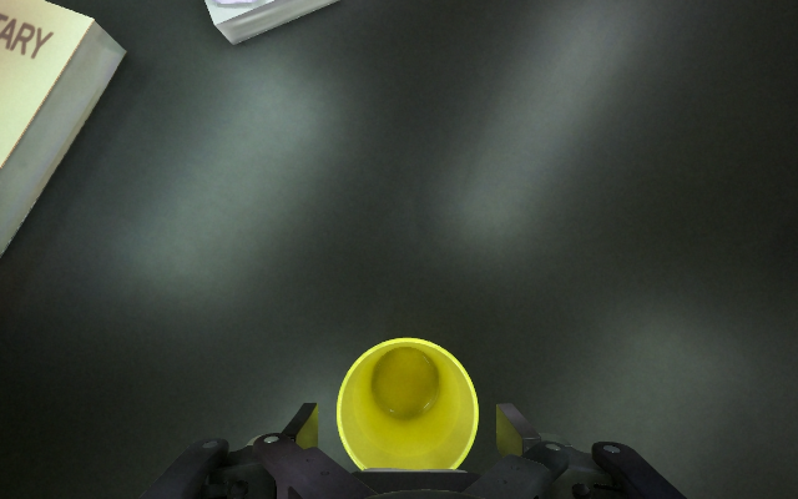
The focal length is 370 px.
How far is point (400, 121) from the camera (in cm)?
31.6
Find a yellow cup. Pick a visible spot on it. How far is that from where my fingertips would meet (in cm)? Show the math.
Where the fingertips would meet: pixel (406, 414), depth ≈ 18.7 cm
Yellow cup: pixel (419, 423), depth ≈ 26.1 cm
Ahead = object depth - fingertip depth = 26.1 - 18.7 = 7.4 cm
Right of the fingertips ≈ 1.1 cm
Down from the fingertips ≈ 4.0 cm
Distance = √(ahead² + right² + down²) = √(7.4² + 1.1² + 4.0²) = 8.5 cm
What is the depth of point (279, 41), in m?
0.328
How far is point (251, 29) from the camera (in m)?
0.323
